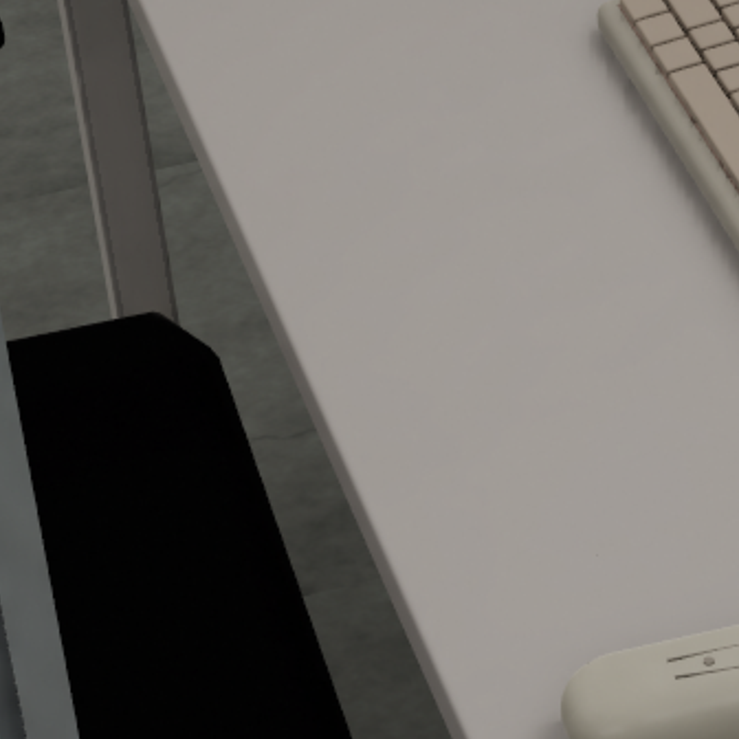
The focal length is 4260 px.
1. Depth check: is the mouse near <678, 689> in front of the point at <247, 194> from the camera's point of view?
[A] No
[B] Yes
B
2. Measure the straight-line distance from the point at <638, 350> to the mouse near <678, 689>.
[A] 0.07 m
[B] 0.04 m
[C] 0.27 m
[D] 0.14 m
C
3. How far is the point at <735, 322> from me, looking through this camera?
[A] 1.81 m
[B] 0.88 m
A
4. How far off is the point at <680, 45> from the point at <179, 487>?
[A] 0.44 m
[B] 0.81 m
[C] 0.13 m
[D] 0.24 m
A
